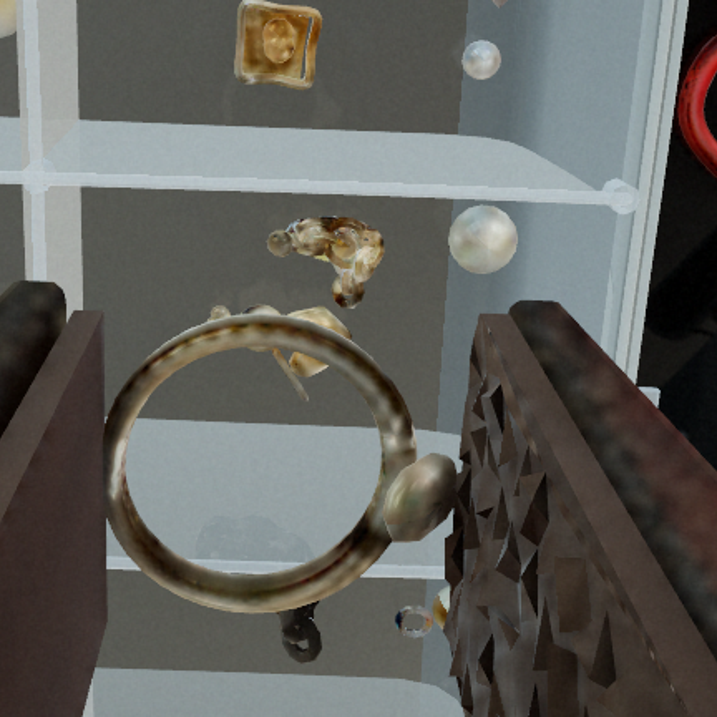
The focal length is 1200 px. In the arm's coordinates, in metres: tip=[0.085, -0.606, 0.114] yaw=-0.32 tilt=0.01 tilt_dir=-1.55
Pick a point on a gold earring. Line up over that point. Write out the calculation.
Gold earring: pixel (344, 258)
Where the gripper would land: (281, 206)
Error right in the picture: about 0.008 m
Error up in the picture: about -0.006 m
Picture right, in the arm's axes = (cos(yaw), sin(yaw)) = (cos(-0.32), sin(-0.32)) = (0.949, -0.315)
Picture up, in the arm's axes = (-sin(yaw), cos(yaw)) = (0.315, 0.949)
Move = error right * picture right + error up * picture up = 0.008 * (0.949, -0.315) + (-0.006) * (0.315, 0.949) = (0.006, -0.008) m
New position = tip + move = (0.085, -0.606) + (0.006, -0.008) = (0.091, -0.614) m
Distance to move = sqrt(0.006^2 + (-0.008)^2) = 0.010 m
Already lined up (within 0.02 m)? 0.010 < 0.02, so yes
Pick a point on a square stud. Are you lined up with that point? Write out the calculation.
Square stud: pixel (273, 60)
Where the gripper would land: (281, 206)
Error right in the picture: about -0.002 m
Error up in the picture: about 0.020 m
Picture right, in the arm's axes = (cos(yaw), sin(yaw)) = (cos(-0.32), sin(-0.32)) = (0.949, -0.315)
Picture up, in the arm's axes = (-sin(yaw), cos(yaw)) = (0.315, 0.949)
Move = error right * picture right + error up * picture up = -0.002 * (0.949, -0.315) + 0.020 * (0.315, 0.949) = (0.004, 0.020) m
New position = tip + move = (0.085, -0.606) + (0.004, 0.020) = (0.089, -0.586) m
Distance to move = sqrt(0.004^2 + 0.020^2) = 0.02040 m
Lined up (within 0.02 m)? 0.02040 >= 0.02, so no
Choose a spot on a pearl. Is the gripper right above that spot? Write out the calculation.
Pearl: pixel (492, 249)
Where the gripper would land: (281, 206)
Error right in the picture: about 0.028 m
Error up in the picture: about -0.002 m
Picture right, in the arm's axes = (cos(yaw), sin(yaw)) = (cos(-0.32), sin(-0.32)) = (0.949, -0.315)
Picture up, in the arm's axes = (-sin(yaw), cos(yaw)) = (0.315, 0.949)
Move = error right * picture right + error up * picture up = 0.028 * (0.949, -0.315) + (-0.002) * (0.315, 0.949) = (0.026, -0.011) m
New position = tip + move = (0.085, -0.606) + (0.026, -0.011) = (0.111, -0.617) m
Distance to move = sqrt(0.026^2 + (-0.011)^2) = 0.028 m
Lined up (within 0.02 m)? 0.028 >= 0.02, so no
